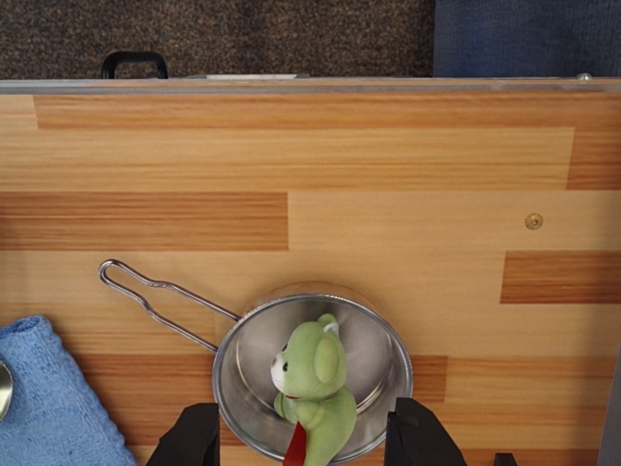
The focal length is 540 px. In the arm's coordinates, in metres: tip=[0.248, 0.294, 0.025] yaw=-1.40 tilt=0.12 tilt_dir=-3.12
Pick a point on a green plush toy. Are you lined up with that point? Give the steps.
Green plush toy: pixel (302, 386)
Going straight down, the gripper lands at: (308, 299)
Error right in the picture ~ -0.002 m
Error up in the picture ~ -0.021 m
Picture right, in the arm's axes = (cos(yaw), sin(yaw)) = (cos(-1.40), sin(-1.40)) = (0.170, -0.985)
Picture up, in the arm's axes = (-sin(yaw), cos(yaw)) = (0.985, 0.170)
Move = error right * picture right + error up * picture up = -0.002 * (0.170, -0.985) + (-0.021) * (0.985, 0.170) = (-0.021, -0.002) m
Goal = tip + move = (0.248, 0.294) + (-0.021, -0.002) = (0.227, 0.292) m
Length of the move = sqrt((-0.021)**2 + (-0.002)**2) = 0.021 m
Lined up (within 0.02 m)? 0.021 >= 0.02, so no
